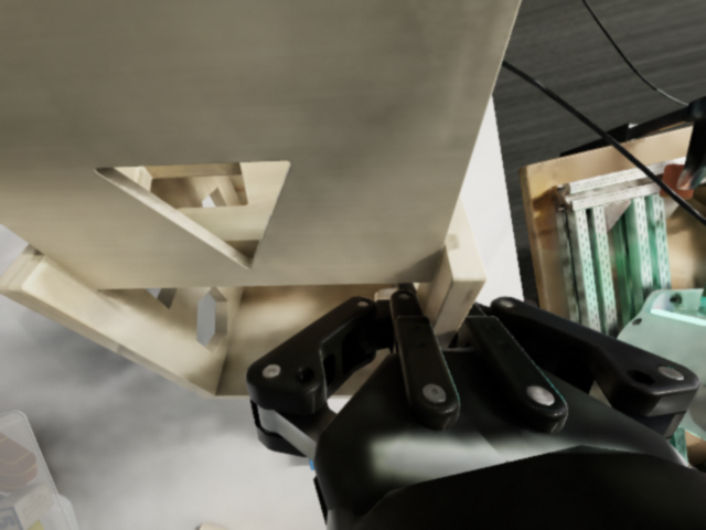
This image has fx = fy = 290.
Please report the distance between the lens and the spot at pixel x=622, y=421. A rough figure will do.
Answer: ~7cm
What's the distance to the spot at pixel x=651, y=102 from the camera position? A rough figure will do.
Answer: ~127cm
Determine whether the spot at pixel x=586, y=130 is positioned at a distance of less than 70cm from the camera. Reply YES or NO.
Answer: NO
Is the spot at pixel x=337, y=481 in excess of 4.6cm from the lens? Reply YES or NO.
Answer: YES
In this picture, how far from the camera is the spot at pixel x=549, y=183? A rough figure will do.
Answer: ~41cm
